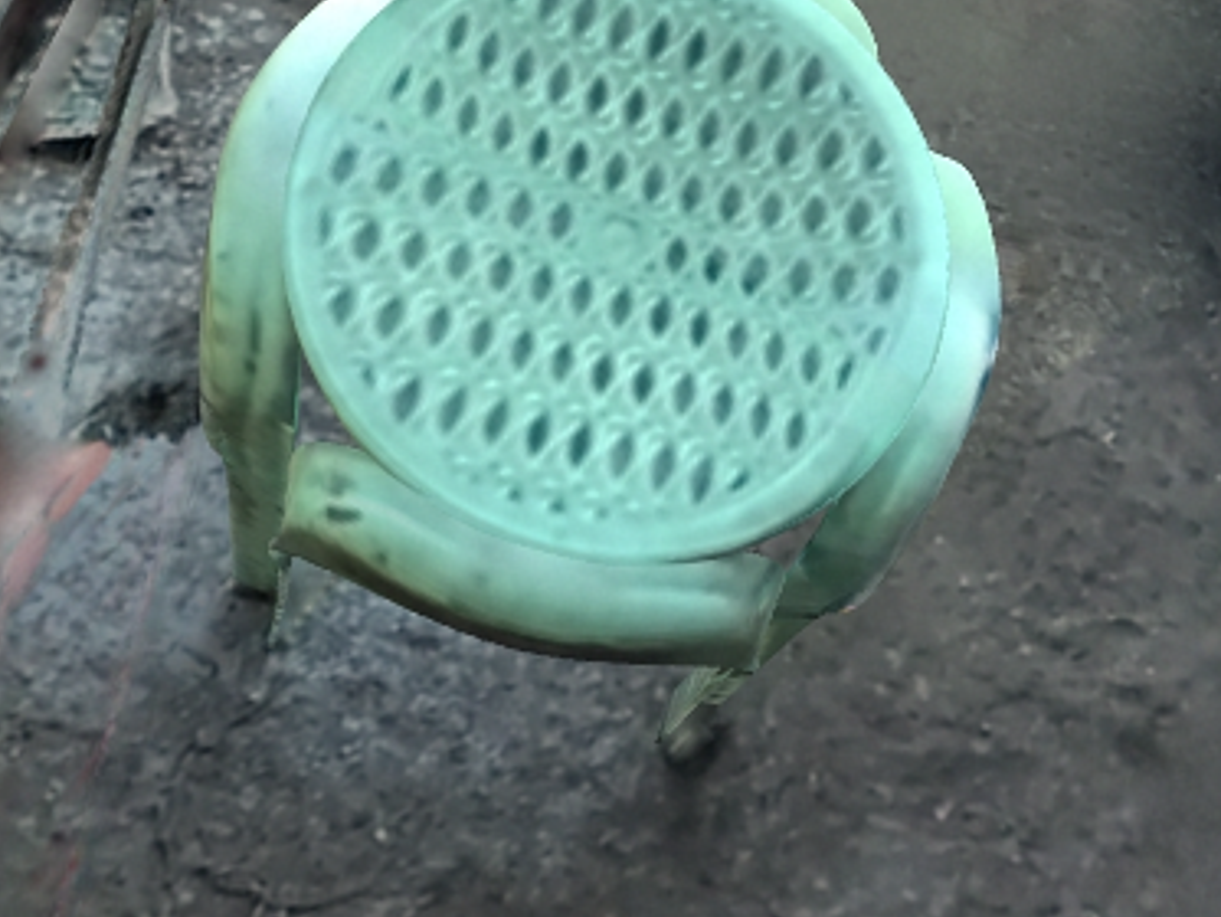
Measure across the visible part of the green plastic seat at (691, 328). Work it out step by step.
True span ≈ 31.7 cm
Edges: (210, 210), (981, 400)
Span in the image = √((981 − 210)² + (400 − 210)²) = 794 px
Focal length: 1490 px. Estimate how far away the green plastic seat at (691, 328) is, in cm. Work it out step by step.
Depth = focal length × true span / span in the image = 1490 × 31.7 / 794 = 59.5 cm
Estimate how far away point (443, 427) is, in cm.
55.3
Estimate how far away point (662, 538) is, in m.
0.555
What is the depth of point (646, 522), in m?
0.555
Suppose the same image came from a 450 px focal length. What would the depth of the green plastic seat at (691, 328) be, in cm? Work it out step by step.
Depth = focal length × true span / span in the image = 450 × 31.7 / 794 = 18.0 cm
